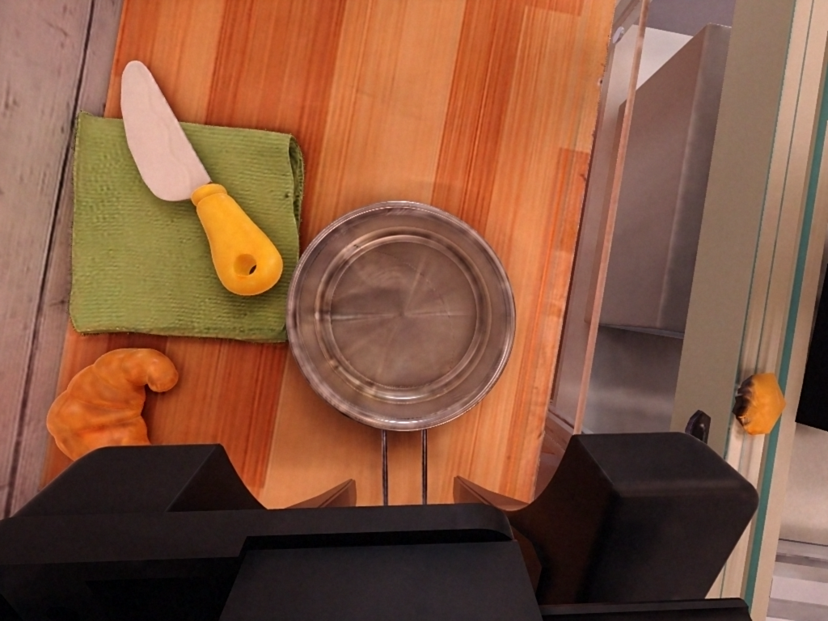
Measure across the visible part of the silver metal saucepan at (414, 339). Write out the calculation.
True size ≈ 9.9 cm
Edges: (340, 217), (461, 415)
Size in pixels = √((461 - 340)² + (415 - 217)²) = 232 px
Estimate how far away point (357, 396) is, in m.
0.154
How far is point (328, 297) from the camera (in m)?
0.166
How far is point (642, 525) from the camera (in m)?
0.043
